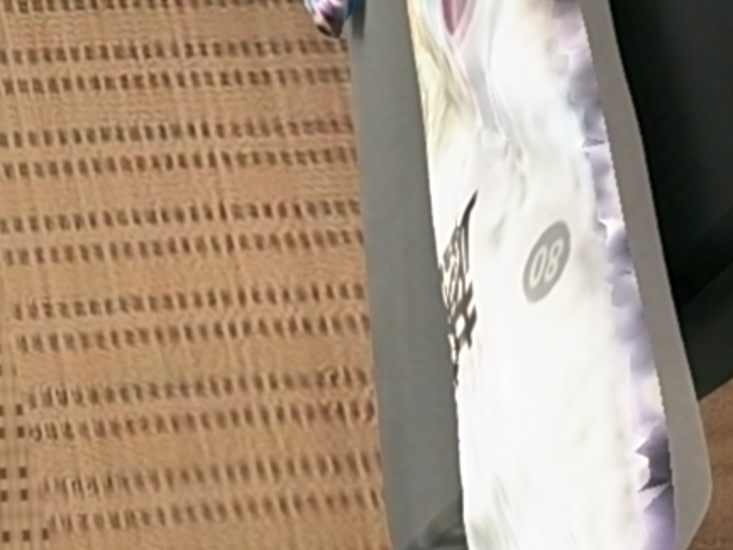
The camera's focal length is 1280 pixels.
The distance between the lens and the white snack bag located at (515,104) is 19 centimeters.
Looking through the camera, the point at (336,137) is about 100 centimeters away.
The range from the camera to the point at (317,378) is 98 centimeters.
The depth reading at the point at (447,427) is 43 centimeters.
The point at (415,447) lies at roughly 53 centimeters from the camera.
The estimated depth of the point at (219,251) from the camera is 99 centimeters.
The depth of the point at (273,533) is 97 centimeters.
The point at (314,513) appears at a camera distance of 97 centimeters.
